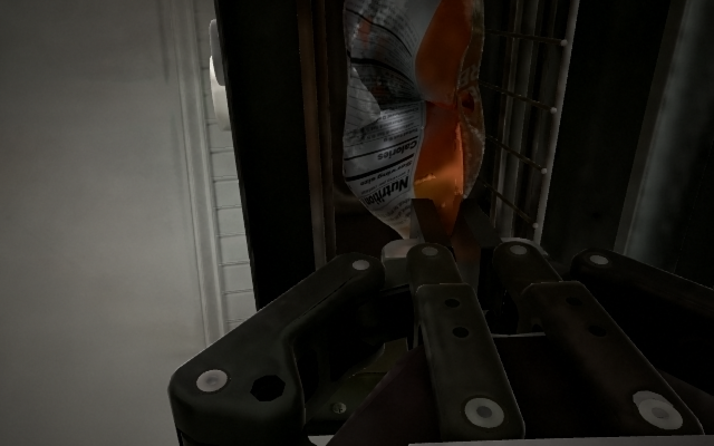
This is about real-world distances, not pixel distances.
Going straight from the spot at 507,352 to the spot at 340,352 covers 4.6 cm.
From where the picture was taken, the oven rack located at 540,215 is about 20.0 cm away.
For the spot at 671,390 versus the spot at 488,149, the deeper object is the spot at 488,149.
The distance of the oven rack located at 540,215 from the spot at 666,263 is about 6.3 cm.
